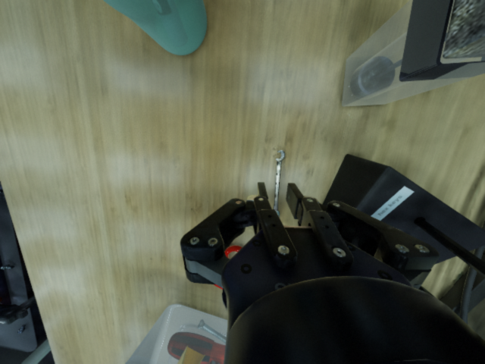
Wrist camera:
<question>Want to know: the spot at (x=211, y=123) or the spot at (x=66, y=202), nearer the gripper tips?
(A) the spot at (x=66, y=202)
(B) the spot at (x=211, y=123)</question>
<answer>(B) the spot at (x=211, y=123)</answer>
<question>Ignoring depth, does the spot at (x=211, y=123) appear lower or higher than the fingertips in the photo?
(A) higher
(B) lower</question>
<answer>(A) higher</answer>
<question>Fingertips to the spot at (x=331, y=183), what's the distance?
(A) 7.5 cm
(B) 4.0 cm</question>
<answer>(A) 7.5 cm</answer>
